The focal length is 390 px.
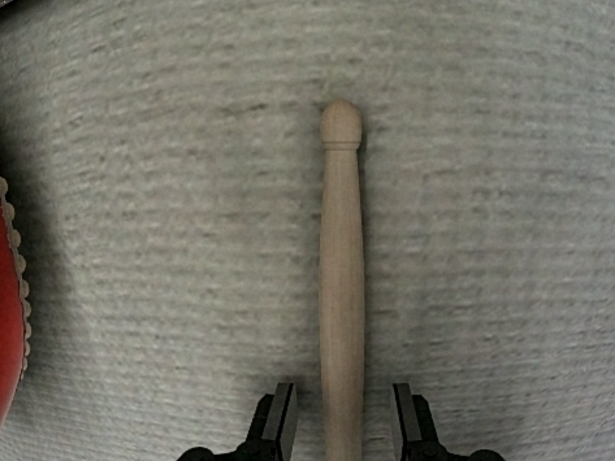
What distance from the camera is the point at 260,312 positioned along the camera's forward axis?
0.15m

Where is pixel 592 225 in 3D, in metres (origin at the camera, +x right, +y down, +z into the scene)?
(0.116, -0.005, 0.132)

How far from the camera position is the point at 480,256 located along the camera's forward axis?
14.1 centimetres

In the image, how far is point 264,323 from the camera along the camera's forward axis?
0.514 feet

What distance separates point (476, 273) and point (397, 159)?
55mm

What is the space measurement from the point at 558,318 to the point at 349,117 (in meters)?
0.12

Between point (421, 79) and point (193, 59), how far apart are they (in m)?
0.08

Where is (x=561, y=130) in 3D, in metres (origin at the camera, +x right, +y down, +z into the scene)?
(0.094, -0.040, 0.124)

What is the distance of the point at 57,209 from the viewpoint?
0.501ft

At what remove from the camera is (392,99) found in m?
0.13

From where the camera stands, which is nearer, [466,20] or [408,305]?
[466,20]

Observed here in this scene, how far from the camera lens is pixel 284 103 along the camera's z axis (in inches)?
5.29

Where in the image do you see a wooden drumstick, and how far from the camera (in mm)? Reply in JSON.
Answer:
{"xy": [336, 298], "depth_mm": 132}

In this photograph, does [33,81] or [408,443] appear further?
[33,81]

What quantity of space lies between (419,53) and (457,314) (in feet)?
0.33

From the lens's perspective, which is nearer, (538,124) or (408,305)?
(538,124)

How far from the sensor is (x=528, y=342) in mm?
147

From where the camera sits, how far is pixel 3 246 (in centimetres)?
13.7
